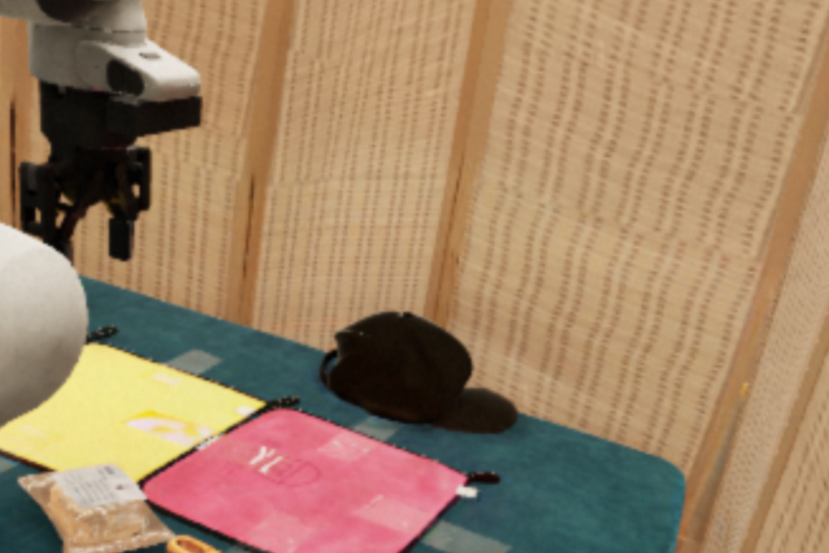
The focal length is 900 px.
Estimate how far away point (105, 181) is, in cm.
78.5
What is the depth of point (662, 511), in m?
1.134
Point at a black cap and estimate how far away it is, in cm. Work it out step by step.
Position in the image: (386, 361)
Edge pixels: (335, 335), (512, 423)
Size in pixels = √((512 − 335)² + (423 − 335)²) = 198 px
True size ≈ 27.6 cm
Distance from the camera = focal length × true size / size in pixels = 900 × 27.6 / 198 = 125.5 cm
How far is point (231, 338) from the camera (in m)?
1.357
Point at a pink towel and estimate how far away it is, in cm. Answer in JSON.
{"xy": [300, 521], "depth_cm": 95.7}
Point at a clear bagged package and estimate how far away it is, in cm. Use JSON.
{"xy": [102, 506], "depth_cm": 85.3}
